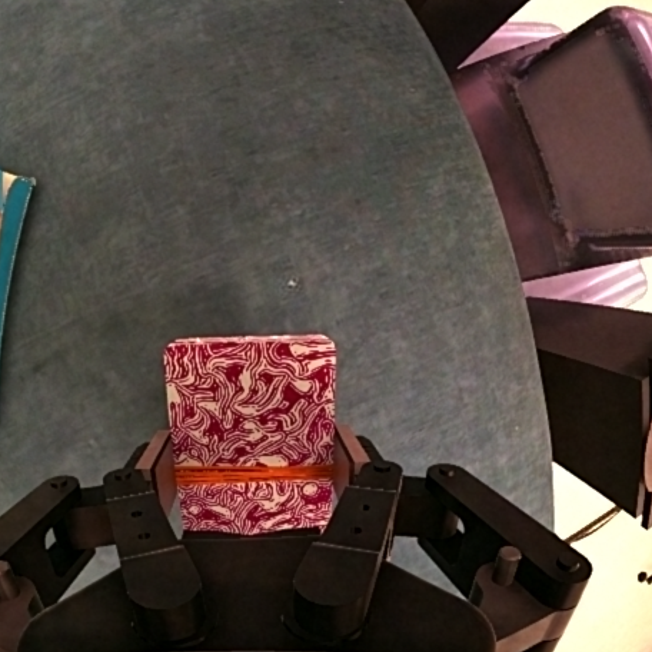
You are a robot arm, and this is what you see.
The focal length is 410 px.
Is point <489, 524> or is point <172, 83> the farther one from the camera? Answer: Point <172, 83>
How far from the camera would you say point <646, 89> is, in centimetres? Answer: 20.9 centimeters
I'm trying to figure out if point <395, 50> or point <595, 431> is closer to the camera. Which? Answer: Point <395, 50>
Say the depth of point <359, 132>. (Unit: centimetres) Answer: 19.2 centimeters
I want to know how far point <239, 439> is from the camera. (Unit: centimetres) Answer: 13.7 centimeters
